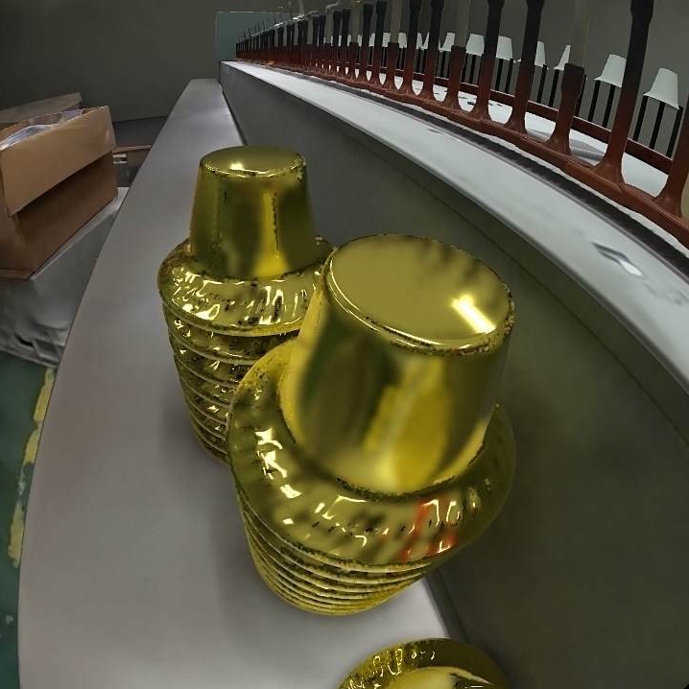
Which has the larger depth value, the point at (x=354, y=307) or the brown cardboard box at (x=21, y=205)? It would be the brown cardboard box at (x=21, y=205).
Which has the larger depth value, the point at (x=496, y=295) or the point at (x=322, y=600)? It would be the point at (x=322, y=600).
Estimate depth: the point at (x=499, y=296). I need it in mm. It's about 88mm away.
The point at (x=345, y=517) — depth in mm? 96mm, roughly.
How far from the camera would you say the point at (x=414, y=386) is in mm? About 78mm.
